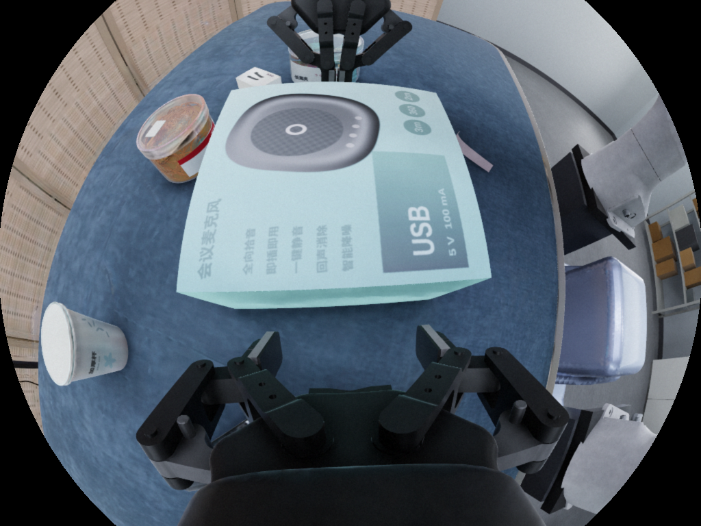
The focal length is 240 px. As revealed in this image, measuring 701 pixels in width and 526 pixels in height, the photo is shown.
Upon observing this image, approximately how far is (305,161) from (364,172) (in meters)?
0.035

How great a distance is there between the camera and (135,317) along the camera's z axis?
179mm

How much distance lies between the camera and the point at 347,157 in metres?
0.134

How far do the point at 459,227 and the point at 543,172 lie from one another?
315 mm

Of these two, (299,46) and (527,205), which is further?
(527,205)

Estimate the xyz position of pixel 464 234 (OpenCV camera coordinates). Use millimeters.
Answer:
(65, -16, 127)

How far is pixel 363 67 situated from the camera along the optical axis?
30.4 centimetres

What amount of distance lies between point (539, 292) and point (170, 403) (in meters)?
0.333

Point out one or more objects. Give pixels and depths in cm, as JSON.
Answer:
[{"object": "teal box", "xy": [408, 227], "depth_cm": 12.5}, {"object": "white paper cup", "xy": [99, 341], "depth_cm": 12.7}, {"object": "pink strip", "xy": [476, 158], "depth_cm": 25.9}]

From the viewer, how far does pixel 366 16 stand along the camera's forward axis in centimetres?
12.7

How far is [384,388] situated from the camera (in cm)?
8.1

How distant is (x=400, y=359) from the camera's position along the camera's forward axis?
19.5 cm

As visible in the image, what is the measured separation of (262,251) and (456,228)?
0.105 metres

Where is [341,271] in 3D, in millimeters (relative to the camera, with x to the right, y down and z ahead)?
(-4, 4, 116)

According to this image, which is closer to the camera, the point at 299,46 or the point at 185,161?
the point at 299,46

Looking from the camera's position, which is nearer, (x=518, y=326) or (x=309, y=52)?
(x=309, y=52)

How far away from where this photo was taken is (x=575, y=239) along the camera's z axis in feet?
1.237

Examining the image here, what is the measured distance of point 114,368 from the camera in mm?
145
